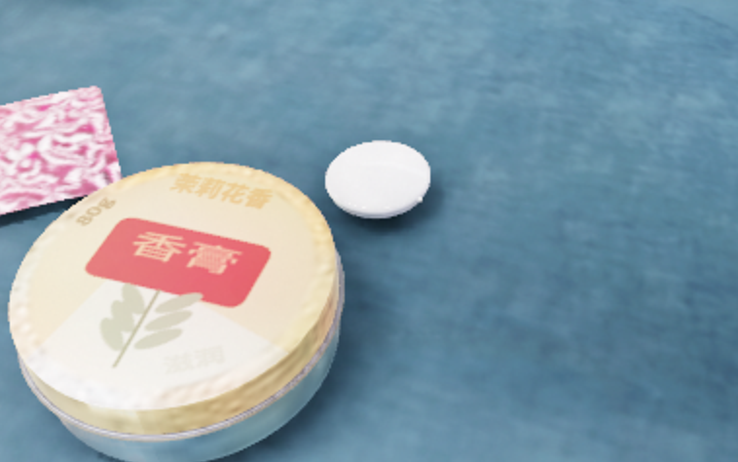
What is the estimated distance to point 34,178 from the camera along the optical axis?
0.280 metres

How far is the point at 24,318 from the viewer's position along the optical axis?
212 mm

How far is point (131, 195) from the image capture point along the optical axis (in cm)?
23.8

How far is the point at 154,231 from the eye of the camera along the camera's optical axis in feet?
0.750

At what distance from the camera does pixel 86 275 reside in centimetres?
22.0

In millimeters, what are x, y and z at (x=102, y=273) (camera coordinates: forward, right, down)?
(220, -62, 10)

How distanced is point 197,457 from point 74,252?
0.187 ft

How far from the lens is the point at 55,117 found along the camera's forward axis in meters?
0.302

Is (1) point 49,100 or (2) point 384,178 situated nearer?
(2) point 384,178

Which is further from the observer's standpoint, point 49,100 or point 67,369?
point 49,100

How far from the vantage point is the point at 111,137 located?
0.968ft

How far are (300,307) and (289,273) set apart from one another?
0.010 metres

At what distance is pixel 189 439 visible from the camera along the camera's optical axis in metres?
0.204

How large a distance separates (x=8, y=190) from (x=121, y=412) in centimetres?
11.1

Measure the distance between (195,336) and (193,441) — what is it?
0.072 feet

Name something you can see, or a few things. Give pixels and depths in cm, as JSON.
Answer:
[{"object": "pink marbled card", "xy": [55, 166], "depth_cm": 28.4}, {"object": "white disc", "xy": [388, 172], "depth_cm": 26.1}]

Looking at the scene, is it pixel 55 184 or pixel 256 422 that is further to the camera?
pixel 55 184

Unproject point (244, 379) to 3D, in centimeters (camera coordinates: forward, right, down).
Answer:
(19.7, -2.6, 3.0)
